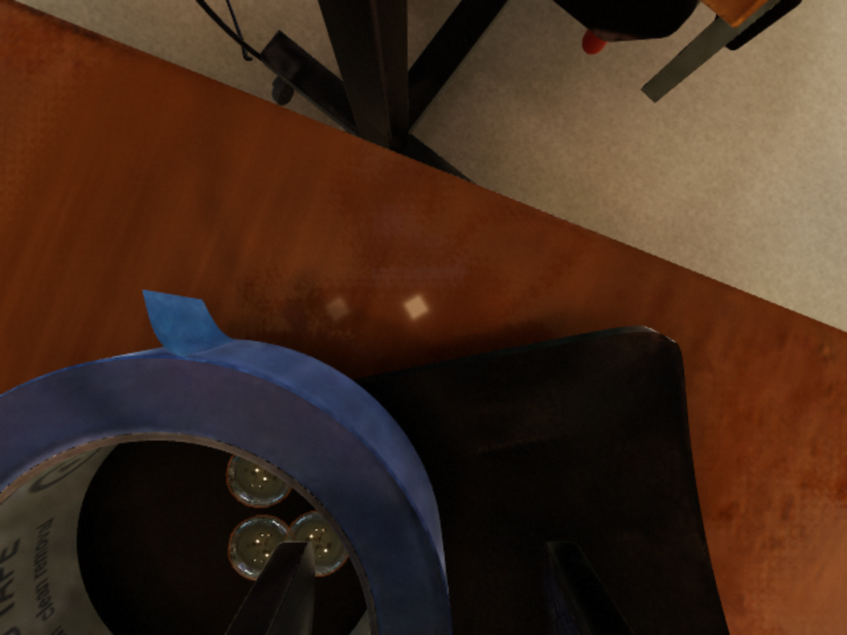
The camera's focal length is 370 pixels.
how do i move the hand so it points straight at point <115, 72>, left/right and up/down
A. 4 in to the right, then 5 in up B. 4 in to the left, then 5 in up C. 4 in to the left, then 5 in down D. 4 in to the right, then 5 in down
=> B. 4 in to the left, then 5 in up
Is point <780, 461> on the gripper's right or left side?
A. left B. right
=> B. right
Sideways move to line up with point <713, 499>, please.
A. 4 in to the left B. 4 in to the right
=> B. 4 in to the right
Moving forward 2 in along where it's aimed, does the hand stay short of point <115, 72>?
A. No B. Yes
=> A. No
